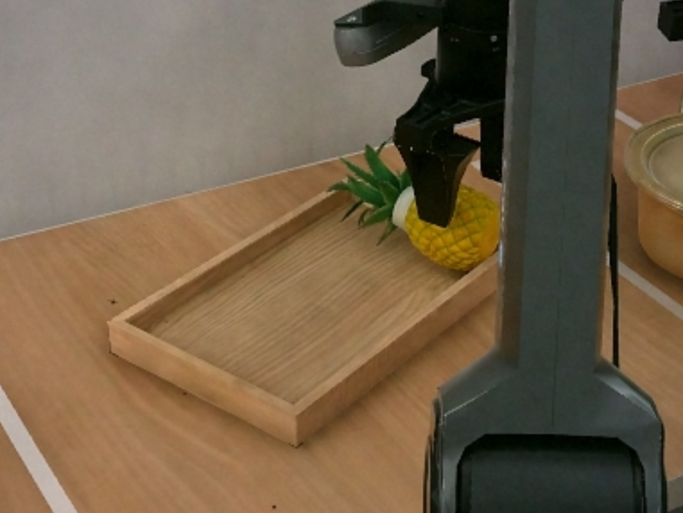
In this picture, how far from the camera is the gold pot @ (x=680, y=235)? 96.4 centimetres
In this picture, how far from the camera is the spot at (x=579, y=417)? 55.5 centimetres
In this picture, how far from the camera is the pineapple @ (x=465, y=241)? 94.2 centimetres
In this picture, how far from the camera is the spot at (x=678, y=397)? 87.0 centimetres
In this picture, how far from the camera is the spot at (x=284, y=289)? 95.3 centimetres
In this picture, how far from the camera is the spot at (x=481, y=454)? 56.2 centimetres
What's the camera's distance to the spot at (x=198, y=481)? 79.6 centimetres
